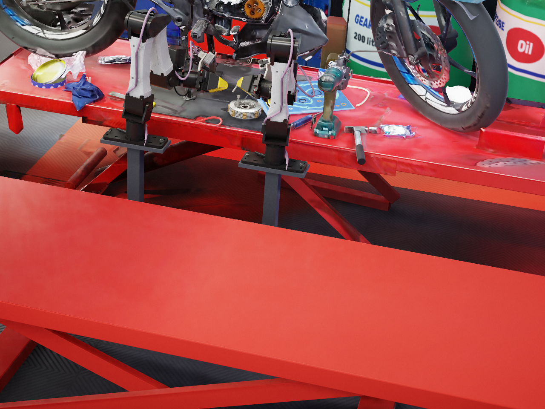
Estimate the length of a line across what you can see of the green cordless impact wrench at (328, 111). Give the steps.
Physical size ≈ 23.7 cm
Edge pixels: (326, 138), (332, 66)
Size in the image = √((332 - 326)² + (138 - 66)²) = 72 px
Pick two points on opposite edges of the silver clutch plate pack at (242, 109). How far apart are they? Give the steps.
Physical size ≈ 11.7 cm
Edge pixels: (227, 109), (262, 109)
Size in the image = 262 - 227 = 35 px
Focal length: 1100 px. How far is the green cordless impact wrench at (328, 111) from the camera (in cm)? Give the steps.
Distance from the camera = focal length × physical size / size in the image = 1100 × 23.7 / 72 = 362.1 cm
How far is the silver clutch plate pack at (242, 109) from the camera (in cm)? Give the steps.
Distance from the camera = focal length × physical size / size in the image = 1100 × 11.7 / 35 = 367.7 cm
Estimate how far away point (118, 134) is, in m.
3.53
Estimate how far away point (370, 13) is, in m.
3.79
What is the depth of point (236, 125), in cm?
367.6
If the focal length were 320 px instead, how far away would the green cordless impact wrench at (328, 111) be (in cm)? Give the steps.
Distance from the camera = focal length × physical size / size in the image = 320 × 23.7 / 72 = 105.3 cm
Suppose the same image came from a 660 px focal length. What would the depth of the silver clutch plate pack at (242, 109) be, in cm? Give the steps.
Distance from the camera = focal length × physical size / size in the image = 660 × 11.7 / 35 = 220.6 cm
